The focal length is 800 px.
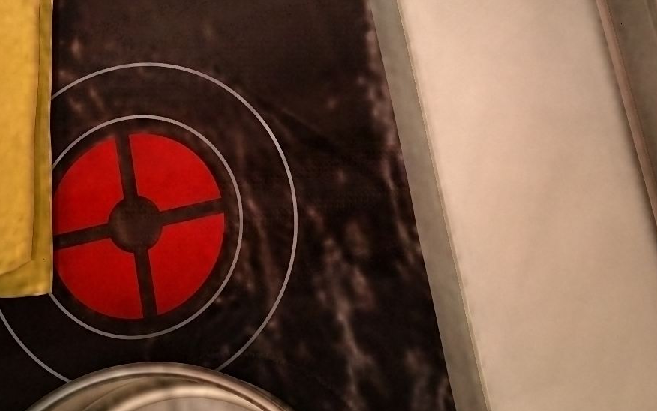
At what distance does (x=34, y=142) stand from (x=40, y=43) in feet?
0.096

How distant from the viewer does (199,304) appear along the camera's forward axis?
0.696 feet

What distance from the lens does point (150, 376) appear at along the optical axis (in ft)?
0.588

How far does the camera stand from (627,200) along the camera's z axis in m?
0.200

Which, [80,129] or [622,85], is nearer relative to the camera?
[622,85]

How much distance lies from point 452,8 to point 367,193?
0.055 meters

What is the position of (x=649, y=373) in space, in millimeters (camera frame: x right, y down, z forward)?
(78, 41, 194)

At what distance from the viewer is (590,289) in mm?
199

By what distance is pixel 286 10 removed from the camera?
0.719 feet

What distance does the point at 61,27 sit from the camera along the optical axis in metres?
0.231

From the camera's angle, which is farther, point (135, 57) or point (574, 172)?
point (135, 57)

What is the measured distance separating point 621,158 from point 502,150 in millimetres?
29

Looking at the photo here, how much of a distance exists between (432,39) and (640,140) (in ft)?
0.195

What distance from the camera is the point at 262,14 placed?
0.722ft

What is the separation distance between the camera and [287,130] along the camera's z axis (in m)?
0.214

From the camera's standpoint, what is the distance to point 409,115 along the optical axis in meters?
0.209

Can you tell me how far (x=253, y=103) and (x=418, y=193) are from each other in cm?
5.1

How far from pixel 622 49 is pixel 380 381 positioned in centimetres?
10.3

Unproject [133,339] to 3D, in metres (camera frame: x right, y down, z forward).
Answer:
(-0.052, 0.036, 0.214)

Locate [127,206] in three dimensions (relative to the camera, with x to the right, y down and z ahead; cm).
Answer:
(-5.5, 0.0, 21.9)
